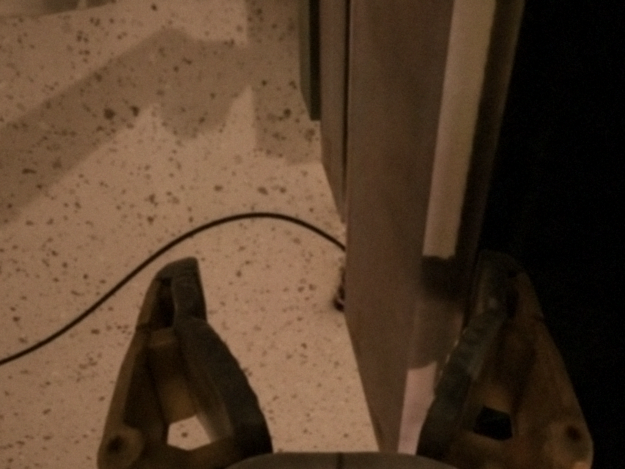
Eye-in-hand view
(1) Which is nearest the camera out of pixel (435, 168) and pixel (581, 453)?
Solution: Pixel (581, 453)
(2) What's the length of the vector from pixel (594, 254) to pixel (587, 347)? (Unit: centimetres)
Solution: 9.1 cm
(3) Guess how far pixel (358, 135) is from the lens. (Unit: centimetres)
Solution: 24.9 cm
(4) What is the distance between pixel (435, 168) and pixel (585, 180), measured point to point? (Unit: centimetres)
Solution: 19.4 cm
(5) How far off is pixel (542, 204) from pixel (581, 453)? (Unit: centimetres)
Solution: 22.9 cm
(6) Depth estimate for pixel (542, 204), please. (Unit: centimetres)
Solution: 29.8 cm
